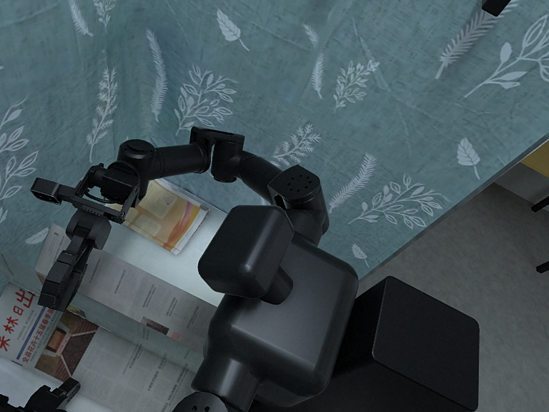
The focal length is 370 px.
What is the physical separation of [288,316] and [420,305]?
0.216 m

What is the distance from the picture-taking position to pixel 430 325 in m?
0.585

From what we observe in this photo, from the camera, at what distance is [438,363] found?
55.3 cm

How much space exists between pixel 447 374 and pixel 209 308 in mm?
585

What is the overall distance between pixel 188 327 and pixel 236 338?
446 mm

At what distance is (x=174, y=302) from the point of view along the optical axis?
37.60 inches

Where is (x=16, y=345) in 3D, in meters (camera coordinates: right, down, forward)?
(-0.617, 0.335, 0.881)

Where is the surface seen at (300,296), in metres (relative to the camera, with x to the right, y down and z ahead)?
(0.045, 0.154, 0.628)

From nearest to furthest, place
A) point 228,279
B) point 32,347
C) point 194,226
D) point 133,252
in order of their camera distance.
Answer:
point 228,279, point 32,347, point 133,252, point 194,226

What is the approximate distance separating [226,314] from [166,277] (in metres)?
0.571

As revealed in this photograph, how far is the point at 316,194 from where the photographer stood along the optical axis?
0.756 meters

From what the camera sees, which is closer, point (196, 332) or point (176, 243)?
point (196, 332)

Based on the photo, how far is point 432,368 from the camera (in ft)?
1.791

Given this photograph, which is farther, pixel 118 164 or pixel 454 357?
pixel 118 164

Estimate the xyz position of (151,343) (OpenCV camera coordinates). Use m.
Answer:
(-0.277, 0.311, 0.832)

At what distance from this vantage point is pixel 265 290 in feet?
1.776

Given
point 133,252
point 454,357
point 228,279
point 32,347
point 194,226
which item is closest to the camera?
point 228,279

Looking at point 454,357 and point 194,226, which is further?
point 194,226

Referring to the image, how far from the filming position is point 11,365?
87.9 cm

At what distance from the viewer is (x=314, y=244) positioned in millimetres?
733

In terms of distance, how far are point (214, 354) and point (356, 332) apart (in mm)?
235

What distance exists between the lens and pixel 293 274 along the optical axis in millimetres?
648

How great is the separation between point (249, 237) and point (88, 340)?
23.50 inches
